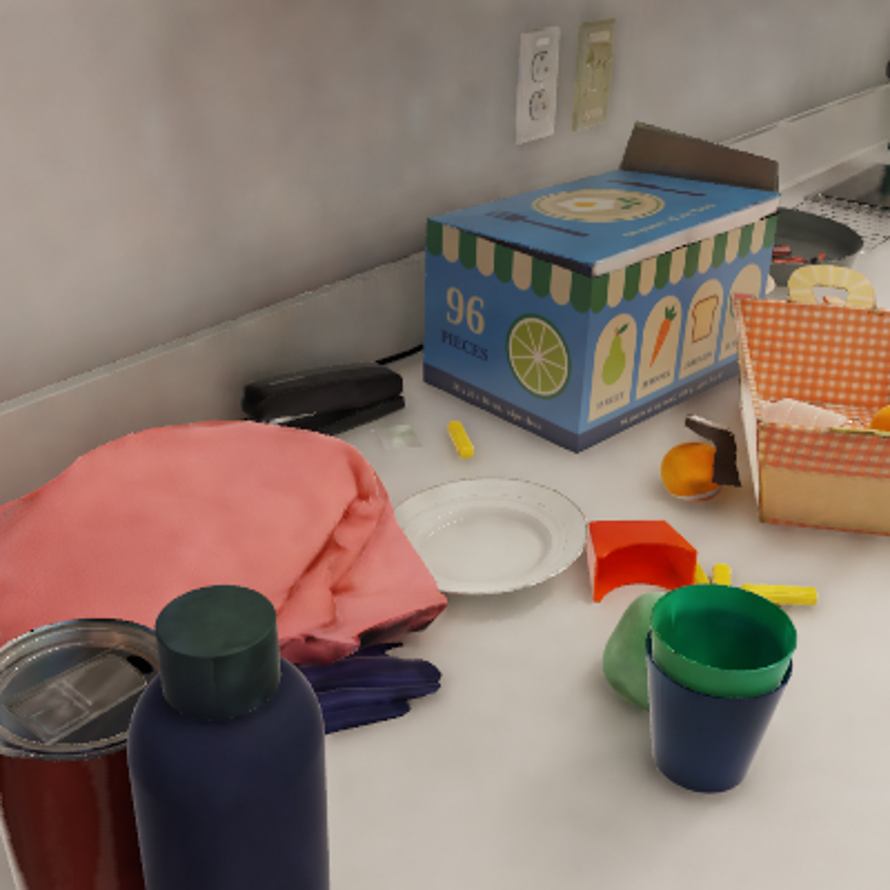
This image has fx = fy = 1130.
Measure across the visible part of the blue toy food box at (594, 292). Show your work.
Physical size ≈ 37.3 cm
Edge pixels: (423, 373), (778, 207)
Size in the image = √((778 − 423)² + (373 − 207)²) = 392 px
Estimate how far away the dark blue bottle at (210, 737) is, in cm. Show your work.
Physical size ≈ 7.0 cm
Edge pixels: (127, 737), (324, 737)
Size in the image = 324 − 127 = 197 px
Depth = focal length × physical size ÷ size in the image = 1130 × 7.0 ÷ 197 = 40.2 cm
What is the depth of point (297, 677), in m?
0.423
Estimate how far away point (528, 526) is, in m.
0.856
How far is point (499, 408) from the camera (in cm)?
103.6
